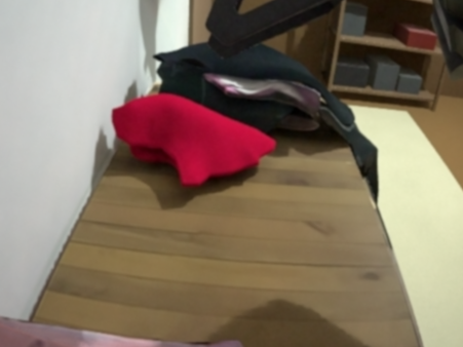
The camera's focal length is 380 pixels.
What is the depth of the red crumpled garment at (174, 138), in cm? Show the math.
True span ≈ 26.5 cm
Opposite edges: (111, 111), (244, 168)
Apparent span = sqrt((244 - 111)^2 + (168 - 111)^2) = 145 px
Distance = focal length * true span / apparent span = 380 * 26.5 / 145 = 69.4 cm
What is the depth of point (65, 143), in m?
0.547
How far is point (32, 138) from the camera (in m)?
0.445
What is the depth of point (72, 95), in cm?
56.0
